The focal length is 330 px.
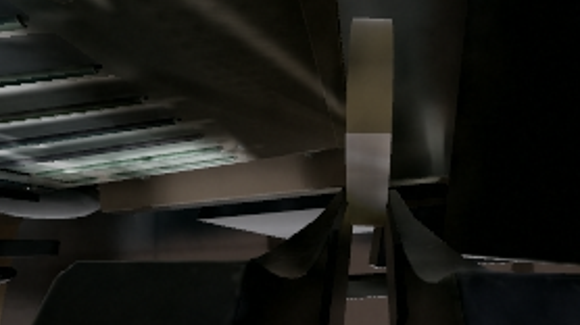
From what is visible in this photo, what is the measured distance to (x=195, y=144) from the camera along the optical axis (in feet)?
0.586

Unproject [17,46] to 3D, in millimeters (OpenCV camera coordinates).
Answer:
(-61, -26, 103)

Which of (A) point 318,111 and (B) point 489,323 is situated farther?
(A) point 318,111

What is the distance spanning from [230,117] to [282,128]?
25 mm

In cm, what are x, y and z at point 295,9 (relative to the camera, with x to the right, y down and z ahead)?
(0.4, -3.6, 8.6)

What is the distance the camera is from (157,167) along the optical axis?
0.689 feet

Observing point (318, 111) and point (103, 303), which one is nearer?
point (103, 303)

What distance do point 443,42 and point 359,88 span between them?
13.7 centimetres

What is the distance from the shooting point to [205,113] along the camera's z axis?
5.55 inches

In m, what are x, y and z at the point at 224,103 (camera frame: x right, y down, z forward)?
(-0.020, -0.020, 0.133)

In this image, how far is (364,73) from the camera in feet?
0.359

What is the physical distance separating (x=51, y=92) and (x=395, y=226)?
112mm

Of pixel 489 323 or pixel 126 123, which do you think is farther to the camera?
pixel 126 123

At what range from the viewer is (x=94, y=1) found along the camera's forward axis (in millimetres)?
85

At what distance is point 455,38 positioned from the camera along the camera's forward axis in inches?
8.07

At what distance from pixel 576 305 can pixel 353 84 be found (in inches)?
3.67

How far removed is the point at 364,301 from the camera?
822 mm

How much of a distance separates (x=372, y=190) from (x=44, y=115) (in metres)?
0.111

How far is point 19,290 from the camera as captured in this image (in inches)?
41.11

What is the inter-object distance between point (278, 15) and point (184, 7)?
20mm

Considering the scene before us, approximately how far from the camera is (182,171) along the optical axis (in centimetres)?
22.2
